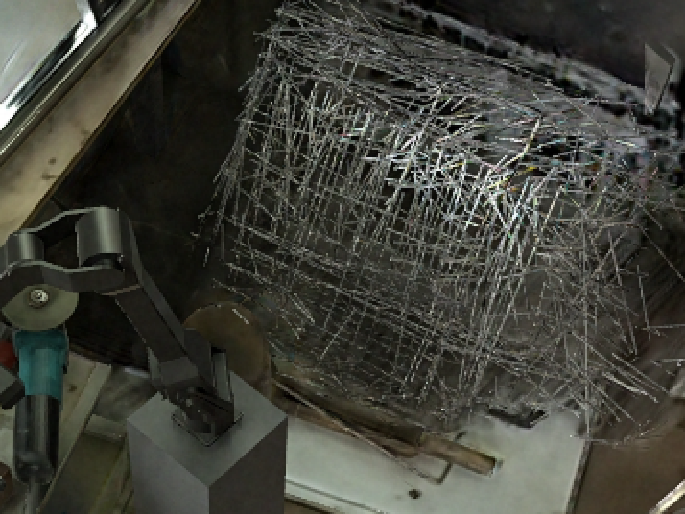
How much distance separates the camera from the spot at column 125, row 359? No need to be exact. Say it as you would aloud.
ten feet
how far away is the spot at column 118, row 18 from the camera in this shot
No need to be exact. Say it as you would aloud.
eight feet
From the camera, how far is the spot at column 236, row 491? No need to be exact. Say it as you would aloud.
seven feet
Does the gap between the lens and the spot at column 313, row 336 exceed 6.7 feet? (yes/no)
yes
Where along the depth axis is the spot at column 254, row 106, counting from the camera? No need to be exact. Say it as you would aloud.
ten feet
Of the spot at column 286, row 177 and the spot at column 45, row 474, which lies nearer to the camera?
the spot at column 45, row 474
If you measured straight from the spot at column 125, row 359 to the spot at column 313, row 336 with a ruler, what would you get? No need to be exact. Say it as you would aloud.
one foot
